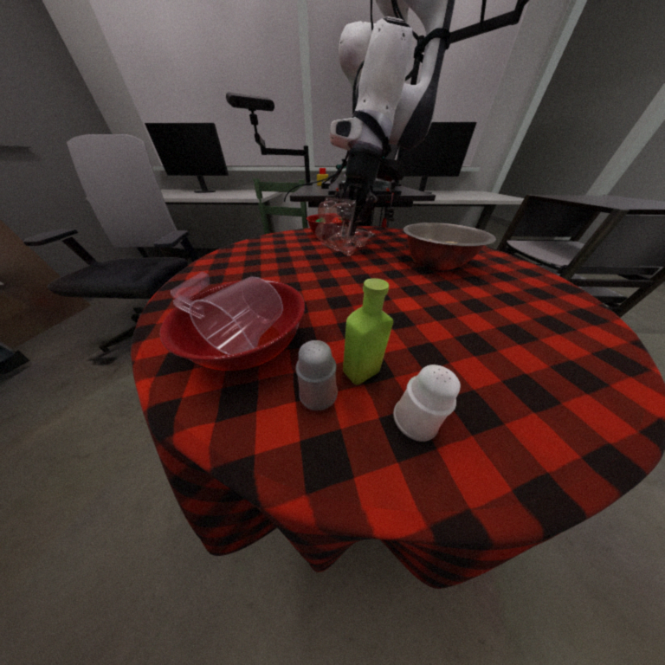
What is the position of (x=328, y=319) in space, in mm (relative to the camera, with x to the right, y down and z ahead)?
(-6, -21, 318)

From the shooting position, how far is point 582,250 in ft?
2.85

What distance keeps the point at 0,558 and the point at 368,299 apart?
1.38 m

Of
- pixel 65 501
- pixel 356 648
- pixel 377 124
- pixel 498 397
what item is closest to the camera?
pixel 498 397

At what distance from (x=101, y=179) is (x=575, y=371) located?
6.568 feet

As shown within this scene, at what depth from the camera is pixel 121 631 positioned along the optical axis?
1.678 feet

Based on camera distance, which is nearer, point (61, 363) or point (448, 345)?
point (448, 345)

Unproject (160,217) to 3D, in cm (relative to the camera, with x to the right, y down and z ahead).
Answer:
(-102.5, -68.4, 114.6)

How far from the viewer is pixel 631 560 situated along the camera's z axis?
1.985ft

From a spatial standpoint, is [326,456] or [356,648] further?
[356,648]

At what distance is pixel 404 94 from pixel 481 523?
2.327 ft

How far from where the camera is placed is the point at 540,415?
19.8cm

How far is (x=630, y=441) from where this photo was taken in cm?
18.0

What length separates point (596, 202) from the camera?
0.91 metres

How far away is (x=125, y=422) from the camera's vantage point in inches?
36.43

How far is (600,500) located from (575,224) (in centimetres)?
188.9

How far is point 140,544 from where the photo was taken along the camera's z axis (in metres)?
0.63
